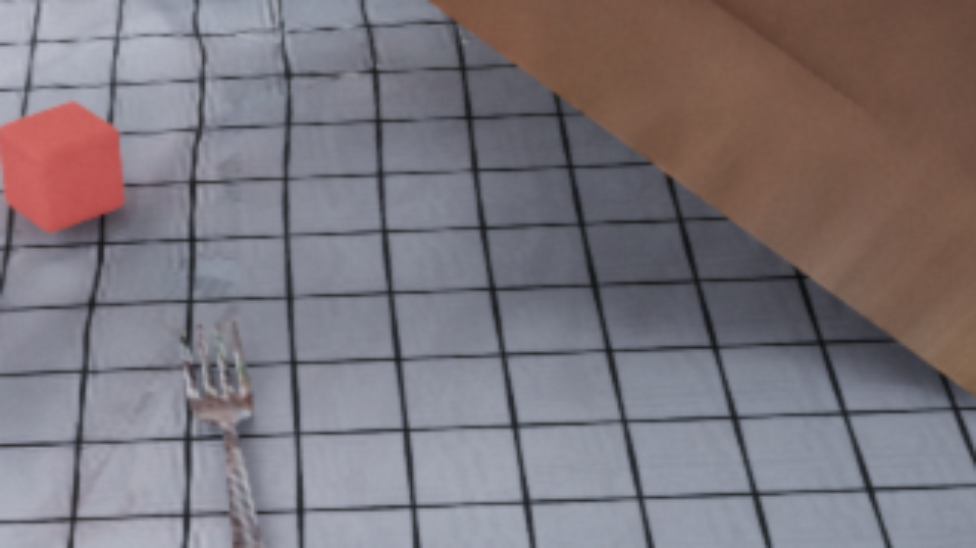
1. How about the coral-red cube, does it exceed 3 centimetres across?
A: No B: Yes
B
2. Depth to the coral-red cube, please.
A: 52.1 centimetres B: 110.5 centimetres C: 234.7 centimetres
B
